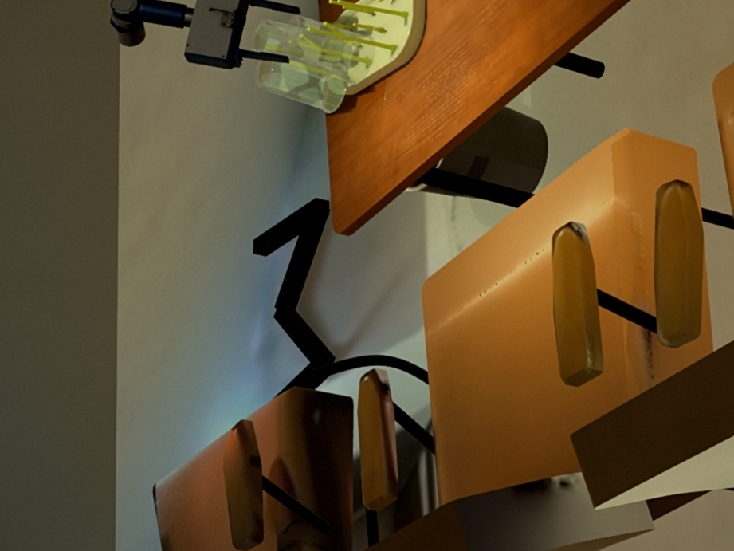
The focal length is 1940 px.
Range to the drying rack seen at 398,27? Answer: 3.49 metres
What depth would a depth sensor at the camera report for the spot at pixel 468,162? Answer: 4.02 metres
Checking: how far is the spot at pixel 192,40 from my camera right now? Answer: 3.47 metres
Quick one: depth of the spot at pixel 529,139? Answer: 4.10 metres
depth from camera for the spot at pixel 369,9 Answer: 3.43 metres
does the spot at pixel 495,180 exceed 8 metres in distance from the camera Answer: nope
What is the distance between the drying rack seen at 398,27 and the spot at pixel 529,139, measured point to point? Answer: 0.69 metres
